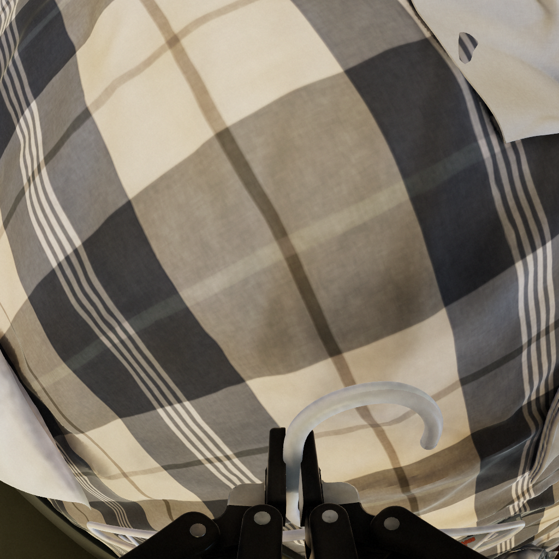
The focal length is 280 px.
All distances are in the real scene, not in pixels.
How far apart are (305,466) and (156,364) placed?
0.545 feet

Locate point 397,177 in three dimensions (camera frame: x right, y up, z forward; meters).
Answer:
(0.065, 0.056, 0.140)

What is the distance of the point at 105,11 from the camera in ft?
0.380

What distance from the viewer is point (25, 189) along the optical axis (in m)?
0.167

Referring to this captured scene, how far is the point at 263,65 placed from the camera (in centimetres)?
12.8

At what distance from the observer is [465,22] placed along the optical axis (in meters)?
0.095

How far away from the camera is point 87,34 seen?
132 mm

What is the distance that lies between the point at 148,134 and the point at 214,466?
299mm

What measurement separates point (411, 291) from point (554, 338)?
15.9 cm

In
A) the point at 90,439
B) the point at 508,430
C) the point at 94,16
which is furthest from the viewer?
the point at 90,439

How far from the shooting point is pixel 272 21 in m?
0.119

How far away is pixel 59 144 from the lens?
15.5cm

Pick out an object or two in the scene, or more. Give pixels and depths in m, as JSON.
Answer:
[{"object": "white clothes hanger", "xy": [305, 426], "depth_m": 0.078}]

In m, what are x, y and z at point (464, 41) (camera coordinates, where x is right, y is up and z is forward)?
(0.111, 0.143, 0.101)

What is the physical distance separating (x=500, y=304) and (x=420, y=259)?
76 mm

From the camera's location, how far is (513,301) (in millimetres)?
152

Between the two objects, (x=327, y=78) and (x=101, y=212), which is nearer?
(x=327, y=78)

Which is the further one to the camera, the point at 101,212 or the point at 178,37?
the point at 101,212
